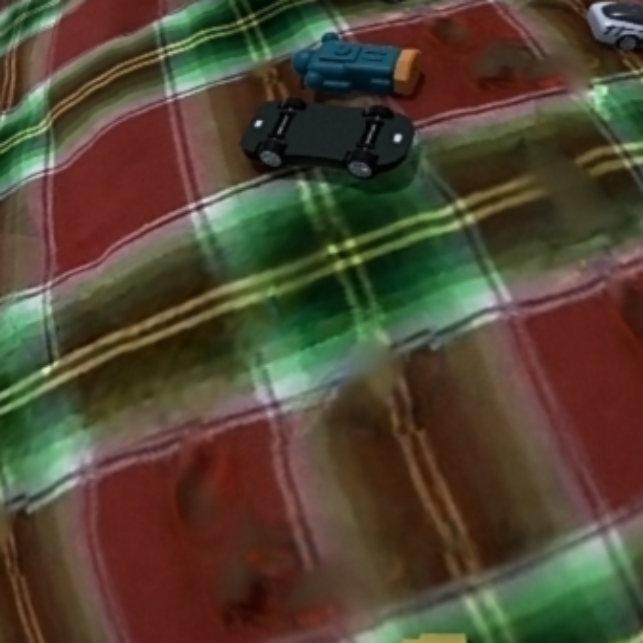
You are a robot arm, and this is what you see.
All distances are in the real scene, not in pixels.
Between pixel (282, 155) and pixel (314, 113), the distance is 2cm.
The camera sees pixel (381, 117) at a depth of 18cm.
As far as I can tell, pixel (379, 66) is 20cm from the camera.
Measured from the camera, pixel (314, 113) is 19cm away.
